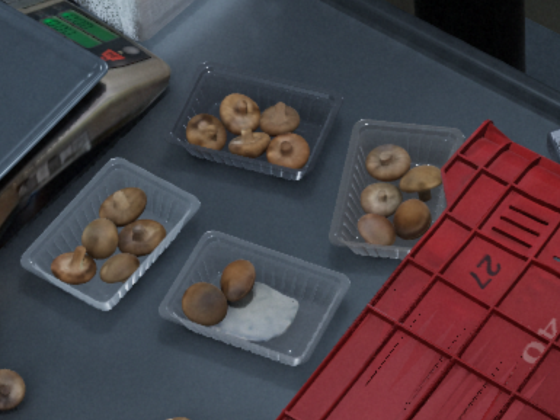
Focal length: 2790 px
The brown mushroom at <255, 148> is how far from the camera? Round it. Roughly 2.9 m
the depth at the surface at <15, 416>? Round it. Roughly 2.8 m
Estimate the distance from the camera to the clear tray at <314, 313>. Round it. Roughly 2.8 m
